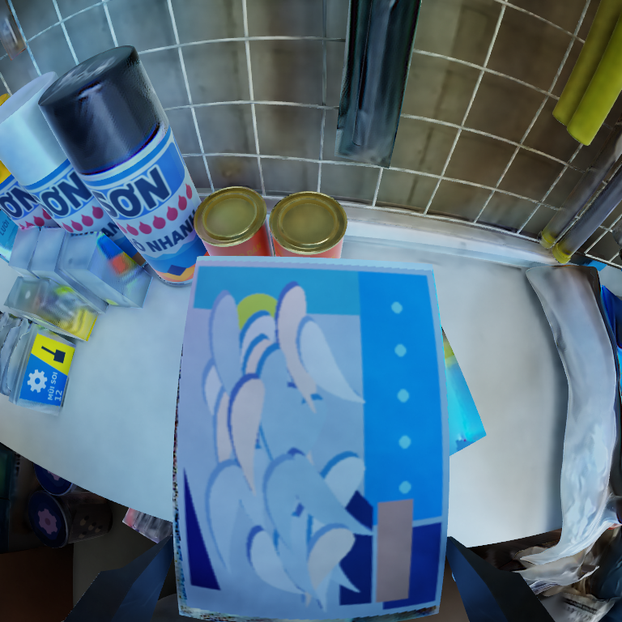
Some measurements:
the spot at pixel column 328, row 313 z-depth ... 12 cm
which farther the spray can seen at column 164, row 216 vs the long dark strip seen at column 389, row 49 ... The spray can
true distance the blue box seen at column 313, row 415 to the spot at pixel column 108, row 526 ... 67 cm
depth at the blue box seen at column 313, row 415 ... 10 cm
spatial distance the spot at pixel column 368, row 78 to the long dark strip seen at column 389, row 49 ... 2 cm
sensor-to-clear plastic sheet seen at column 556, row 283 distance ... 25 cm
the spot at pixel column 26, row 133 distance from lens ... 11 cm
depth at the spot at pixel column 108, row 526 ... 44 cm
